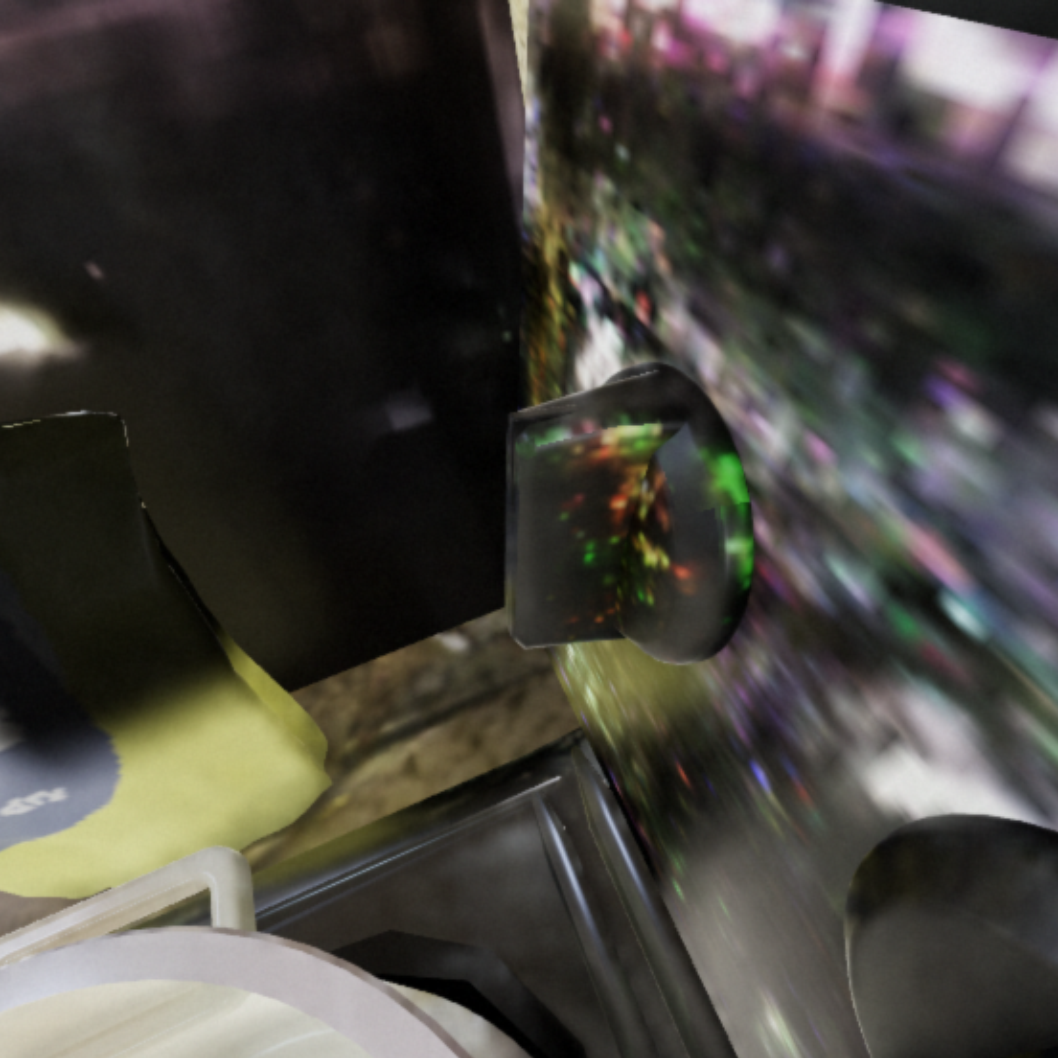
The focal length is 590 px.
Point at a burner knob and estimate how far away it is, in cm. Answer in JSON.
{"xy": [652, 480], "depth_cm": 7.3}
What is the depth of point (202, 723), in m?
0.26
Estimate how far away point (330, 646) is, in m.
0.39
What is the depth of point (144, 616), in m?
0.23
